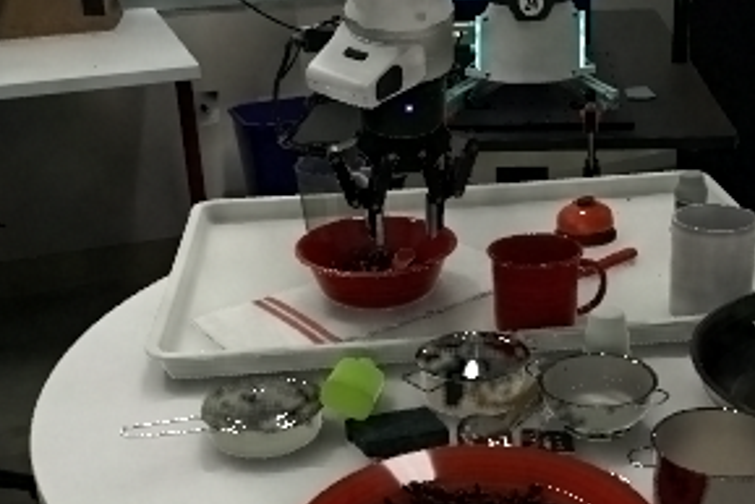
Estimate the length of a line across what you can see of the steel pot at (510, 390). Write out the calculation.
True span: about 8.6 cm
Edge pixels: (423, 393), (525, 393)
Span in pixels = 525 - 423 = 102 px
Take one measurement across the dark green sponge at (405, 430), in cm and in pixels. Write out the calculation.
True span: about 7.8 cm
Edge pixels: (347, 441), (443, 424)
Span in pixels = sqrt((443 - 347)^2 + (441 - 424)^2) = 97 px
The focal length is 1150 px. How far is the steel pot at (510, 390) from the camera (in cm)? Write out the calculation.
Distance from the camera = focal length * true span / span in pixels = 1150 * 8.6 / 102 = 97.0 cm
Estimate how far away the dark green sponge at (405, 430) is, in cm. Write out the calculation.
Distance from the camera = focal length * true span / span in pixels = 1150 * 7.8 / 97 = 92.5 cm
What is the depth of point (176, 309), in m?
1.131
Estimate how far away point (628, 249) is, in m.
1.264
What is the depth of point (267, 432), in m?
0.893
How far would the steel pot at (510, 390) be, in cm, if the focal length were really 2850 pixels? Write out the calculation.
Distance from the camera = focal length * true span / span in pixels = 2850 * 8.6 / 102 = 240.3 cm
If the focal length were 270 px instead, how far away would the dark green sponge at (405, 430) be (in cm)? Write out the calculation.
Distance from the camera = focal length * true span / span in pixels = 270 * 7.8 / 97 = 21.7 cm
